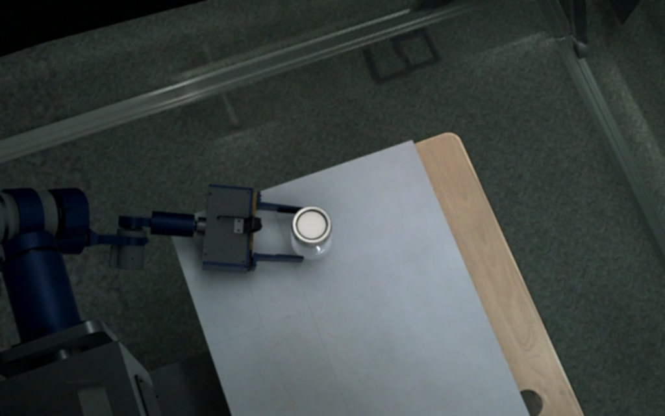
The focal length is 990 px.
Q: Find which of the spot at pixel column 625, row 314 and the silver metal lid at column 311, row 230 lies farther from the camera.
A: the spot at pixel column 625, row 314
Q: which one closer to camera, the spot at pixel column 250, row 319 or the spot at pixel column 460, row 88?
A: the spot at pixel column 250, row 319
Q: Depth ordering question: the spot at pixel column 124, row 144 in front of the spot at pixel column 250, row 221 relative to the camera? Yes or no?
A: no
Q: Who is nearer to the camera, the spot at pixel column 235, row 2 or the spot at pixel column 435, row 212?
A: the spot at pixel column 435, row 212
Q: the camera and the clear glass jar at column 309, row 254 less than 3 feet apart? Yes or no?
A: no
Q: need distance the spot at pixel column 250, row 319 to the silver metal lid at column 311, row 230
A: approx. 0.7 feet
